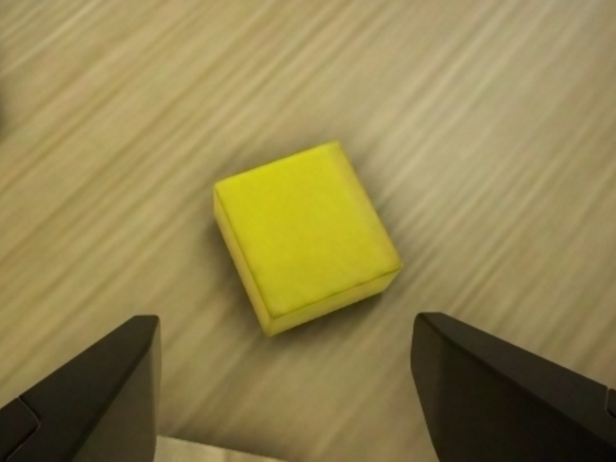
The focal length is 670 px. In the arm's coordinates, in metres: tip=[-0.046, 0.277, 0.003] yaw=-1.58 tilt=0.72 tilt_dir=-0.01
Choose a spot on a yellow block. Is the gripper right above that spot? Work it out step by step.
Yellow block: at (295, 217)
Where the gripper would land: (271, 380)
Offset right in the image ≈ 0.005 m
Offset up in the image ≈ 0.031 m
Image right, in the arm's axes = (cos(yaw), sin(yaw)) = (cos(-1.58), sin(-1.58)) = (-0.009, -1.000)
Image up, in the arm's axes = (-sin(yaw), cos(yaw)) = (1.000, -0.009)
Move = offset right × image right + offset up × image up = 0.005 × (-0.009, -1.000) + 0.031 × (1.000, -0.009) = (0.031, -0.005) m
Target = tip + move = (-0.046, 0.277) + (0.031, -0.005) = (-0.015, 0.272) m
Distance to move = √(0.031² + (-0.005)²) = 0.031 m
Lined up (within 0.02 m)? 0.031 ≥ 0.02, so no
